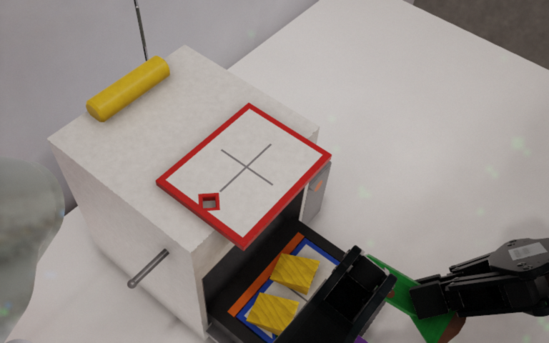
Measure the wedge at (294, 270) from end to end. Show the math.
True span ~ 2.9 cm
Edge pixels: (287, 287), (300, 257)
Span in the image = sqrt((300 - 287)**2 + (287 - 257)**2) = 33 px
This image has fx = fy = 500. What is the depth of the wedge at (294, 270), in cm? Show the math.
Depth = focal length * true span / span in the image = 500 * 2.9 / 33 = 43.9 cm
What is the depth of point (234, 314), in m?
0.429
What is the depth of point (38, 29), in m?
0.417
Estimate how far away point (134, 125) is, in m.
0.383
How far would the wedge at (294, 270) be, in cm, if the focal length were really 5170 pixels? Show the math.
Depth = focal length * true span / span in the image = 5170 * 2.9 / 33 = 454.3 cm
